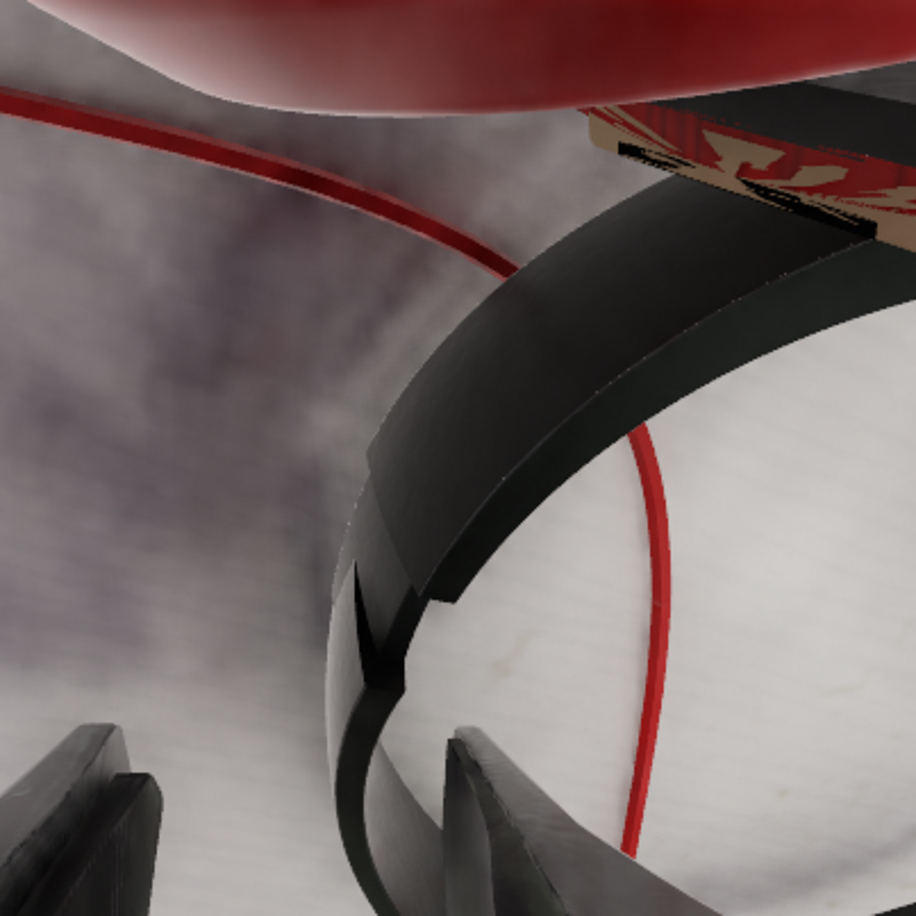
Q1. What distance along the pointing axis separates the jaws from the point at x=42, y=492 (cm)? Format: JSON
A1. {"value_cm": 1.7}

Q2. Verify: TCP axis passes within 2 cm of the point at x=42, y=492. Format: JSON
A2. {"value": false}

